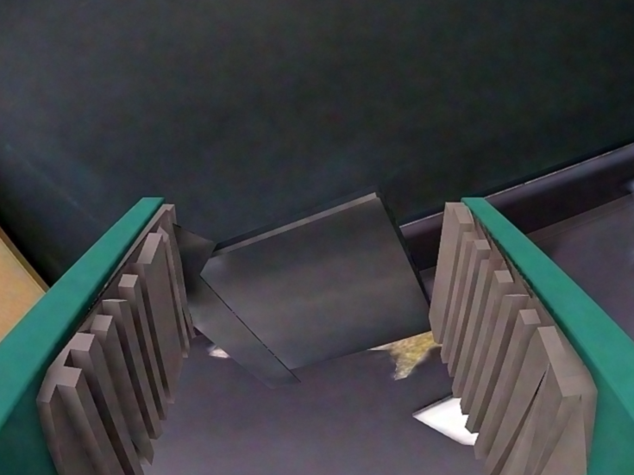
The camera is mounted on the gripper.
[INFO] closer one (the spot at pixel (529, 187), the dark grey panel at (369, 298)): the dark grey panel at (369, 298)
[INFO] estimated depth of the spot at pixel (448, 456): 7.4 inches
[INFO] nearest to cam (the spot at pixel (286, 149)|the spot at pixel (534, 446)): the spot at pixel (534, 446)
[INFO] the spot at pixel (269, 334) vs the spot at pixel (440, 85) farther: the spot at pixel (440, 85)
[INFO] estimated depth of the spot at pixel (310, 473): 7.5 inches
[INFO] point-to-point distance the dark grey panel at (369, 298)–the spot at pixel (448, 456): 5.9 inches
